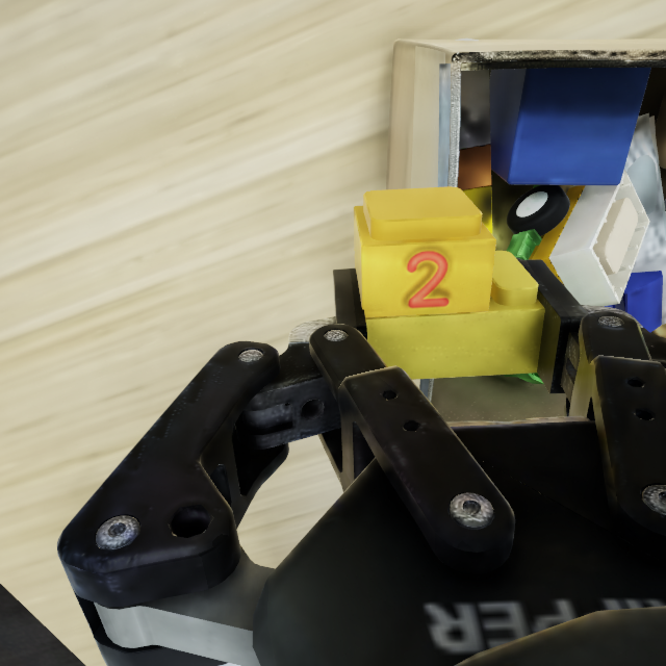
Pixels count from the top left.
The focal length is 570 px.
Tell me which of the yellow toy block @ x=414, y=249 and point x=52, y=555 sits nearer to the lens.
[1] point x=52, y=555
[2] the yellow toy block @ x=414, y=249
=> [2] the yellow toy block @ x=414, y=249
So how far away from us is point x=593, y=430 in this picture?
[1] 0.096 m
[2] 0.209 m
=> [1] 0.096 m
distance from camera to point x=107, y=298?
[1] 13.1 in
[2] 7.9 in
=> [1] 13.1 in
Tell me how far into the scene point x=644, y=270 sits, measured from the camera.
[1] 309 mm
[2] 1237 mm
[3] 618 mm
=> [1] 309 mm
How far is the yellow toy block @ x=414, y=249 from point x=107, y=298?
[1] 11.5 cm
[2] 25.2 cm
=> [2] 25.2 cm
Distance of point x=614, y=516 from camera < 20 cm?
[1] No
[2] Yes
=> [2] Yes
